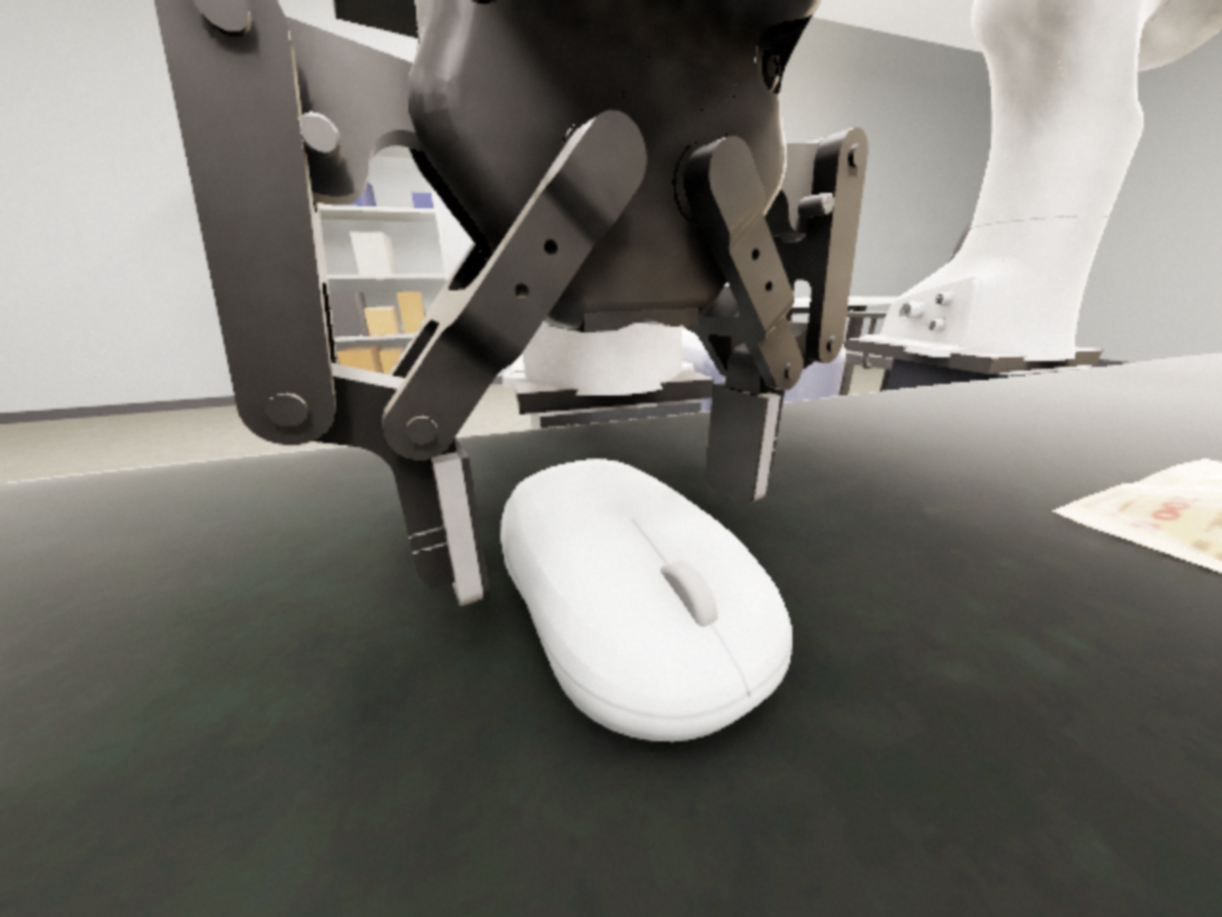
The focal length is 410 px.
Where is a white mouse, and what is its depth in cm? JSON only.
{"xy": [589, 547], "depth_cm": 10.5}
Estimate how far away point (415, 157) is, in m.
0.074
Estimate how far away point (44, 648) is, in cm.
11.3
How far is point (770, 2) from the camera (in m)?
0.070
